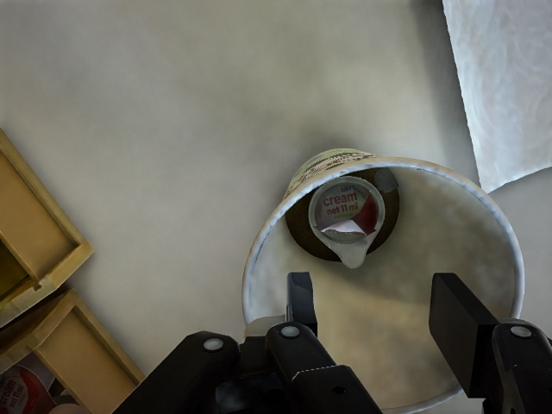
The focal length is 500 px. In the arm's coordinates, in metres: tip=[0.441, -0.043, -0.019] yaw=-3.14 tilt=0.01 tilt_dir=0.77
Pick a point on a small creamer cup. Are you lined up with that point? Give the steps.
Small creamer cup: pixel (353, 198)
Spot straight below the gripper: (343, 232)
Offset right in the image ≈ 0.005 m
Offset up in the image ≈ 0.014 m
Image right, in the arm's axes = (cos(yaw), sin(yaw)) = (cos(-3.14), sin(-3.14)) = (-1.000, -0.002)
Image up, in the arm's axes = (-sin(yaw), cos(yaw)) = (0.002, -1.000)
Move = offset right × image right + offset up × image up = 0.005 × (-1.000, -0.002) + 0.014 × (0.002, -1.000) = (-0.005, -0.014) m
New position = tip + move = (0.441, -0.043) + (-0.005, -0.014) = (0.436, -0.057) m
Distance to move = √((-0.005)² + (-0.014)²) = 0.015 m
Lined up (within 0.02 m)? 0.015 < 0.02, so yes
